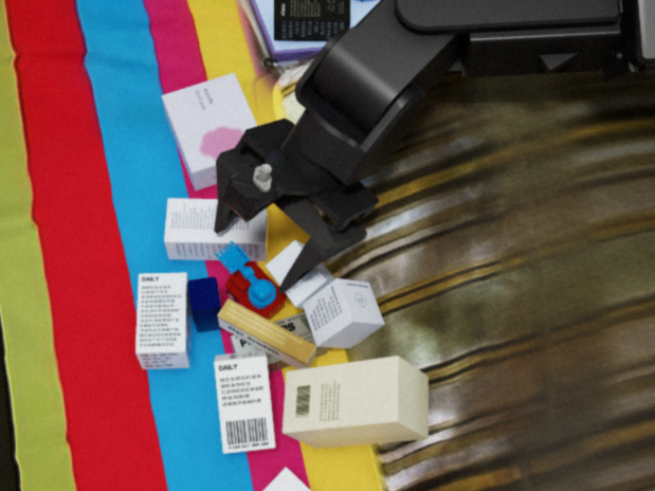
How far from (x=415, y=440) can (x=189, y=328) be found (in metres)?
0.206

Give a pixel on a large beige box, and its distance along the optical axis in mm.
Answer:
(350, 416), 700 mm

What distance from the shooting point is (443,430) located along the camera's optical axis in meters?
0.721

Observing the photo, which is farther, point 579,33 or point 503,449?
point 503,449

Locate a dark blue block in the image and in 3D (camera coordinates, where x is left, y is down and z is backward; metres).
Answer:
(200,308), at (0.100, 0.050, -0.758)

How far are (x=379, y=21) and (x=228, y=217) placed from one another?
20.8 centimetres

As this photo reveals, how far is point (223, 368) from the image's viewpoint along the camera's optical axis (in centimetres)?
72.4

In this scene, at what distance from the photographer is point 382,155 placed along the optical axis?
2.303ft

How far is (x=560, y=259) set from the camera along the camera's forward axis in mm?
738

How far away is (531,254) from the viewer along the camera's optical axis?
29.24 inches

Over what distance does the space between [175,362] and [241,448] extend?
0.095 m

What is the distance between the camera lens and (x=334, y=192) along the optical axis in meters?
0.716

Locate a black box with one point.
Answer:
(311,19)

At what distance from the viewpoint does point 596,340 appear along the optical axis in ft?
2.330

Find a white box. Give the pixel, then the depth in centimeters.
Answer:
(243, 371), 72.5 centimeters

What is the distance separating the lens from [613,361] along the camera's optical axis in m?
0.703

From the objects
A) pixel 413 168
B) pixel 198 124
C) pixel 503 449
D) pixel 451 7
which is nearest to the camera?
pixel 451 7

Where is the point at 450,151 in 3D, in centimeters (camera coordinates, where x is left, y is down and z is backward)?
(-10.0, -7.6, -79.0)

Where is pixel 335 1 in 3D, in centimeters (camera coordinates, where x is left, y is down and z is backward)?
(-0.9, -26.5, -104.7)

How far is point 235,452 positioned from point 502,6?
0.375 m

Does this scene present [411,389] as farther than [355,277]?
No
